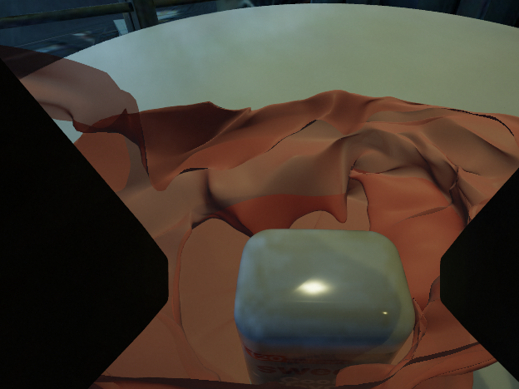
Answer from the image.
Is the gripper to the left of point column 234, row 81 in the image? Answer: no
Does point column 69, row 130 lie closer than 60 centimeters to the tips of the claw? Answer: yes
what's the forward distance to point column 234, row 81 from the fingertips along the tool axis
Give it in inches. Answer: It's 13.0 inches.
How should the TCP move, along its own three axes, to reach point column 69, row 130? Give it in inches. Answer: Move 9.2 inches left, 2.0 inches up and 9.5 inches forward.
